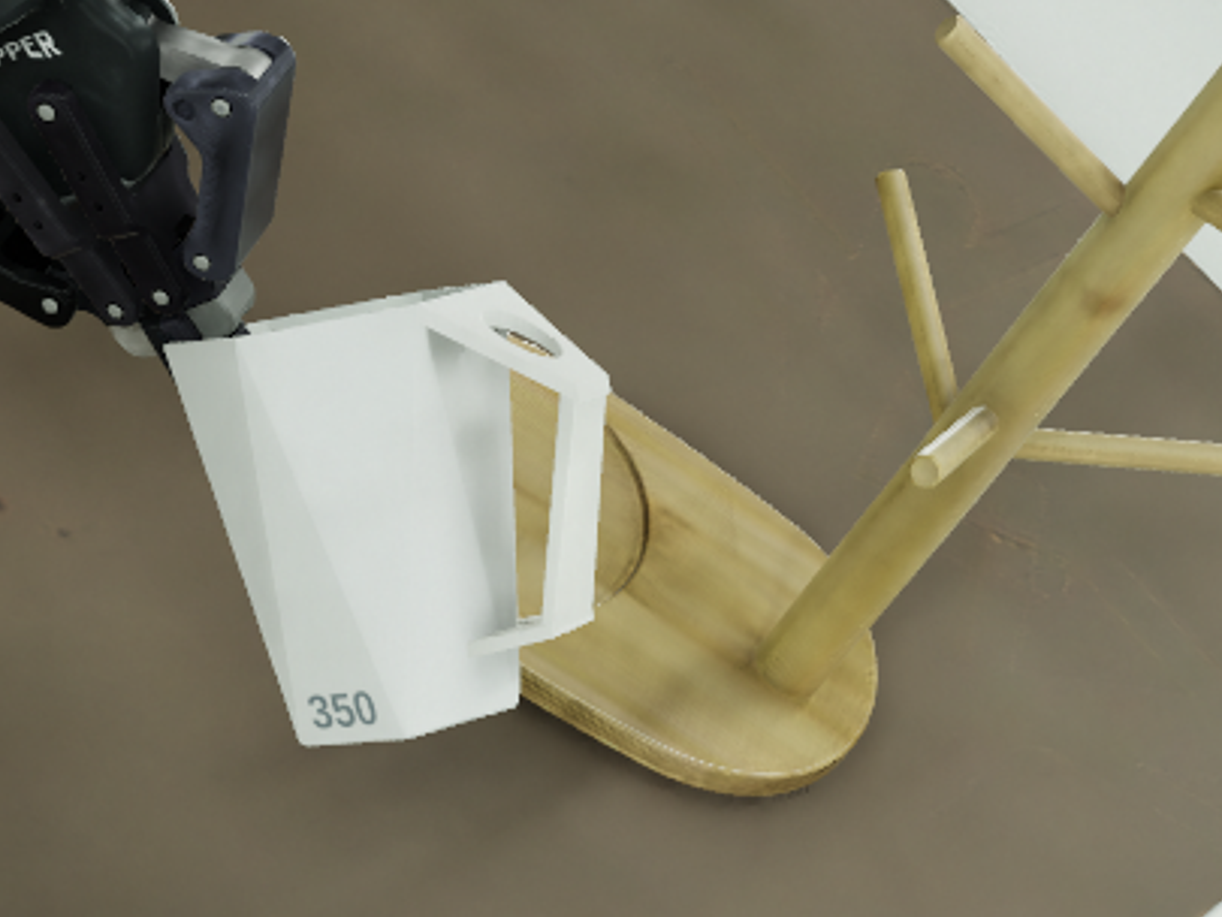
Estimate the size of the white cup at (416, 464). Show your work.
Physical span ≈ 10.9 cm
Edge pixels: (367, 301), (491, 714)
Apparent span = √((491 − 367)² + (714 − 301)²) = 431 px
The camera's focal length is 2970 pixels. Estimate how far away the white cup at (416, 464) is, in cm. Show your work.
Distance = focal length × physical span / apparent span = 2970 × 10.9 / 431 = 75.1 cm
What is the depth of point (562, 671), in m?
0.946
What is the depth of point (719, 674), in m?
0.975
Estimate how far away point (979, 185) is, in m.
1.235
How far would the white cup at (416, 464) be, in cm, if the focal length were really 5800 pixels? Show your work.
Distance = focal length × physical span / apparent span = 5800 × 10.9 / 431 = 146.7 cm
